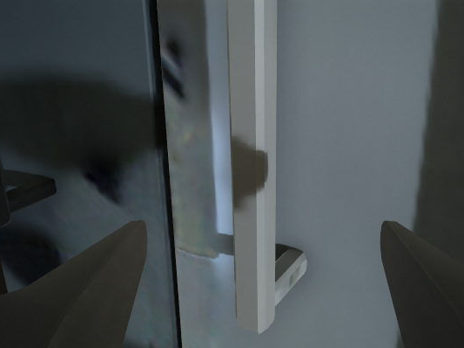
How far is point (326, 74) laterally from where the fingertips are? (Unit: cm) A rough figure will do.
2 cm to the right
how far forward must the claw go to be level with point (218, 136)
A: 4 cm B: 8 cm
B
Exercise: find the lateral displacement from the fingertips to point (163, 143).
A: 4 cm to the right B: 4 cm to the left
B
Where does point (218, 136) sit, left or right, with respect to the gripper?
A: left B: right
A
Looking through the wrist camera, do I go up or down to face point (326, 74) head-on?
A: up B: down
A
What is the depth gap between the gripper fingertips and point (326, 74), along the approach direction only?
A: 7 cm B: 3 cm C: 4 cm
A
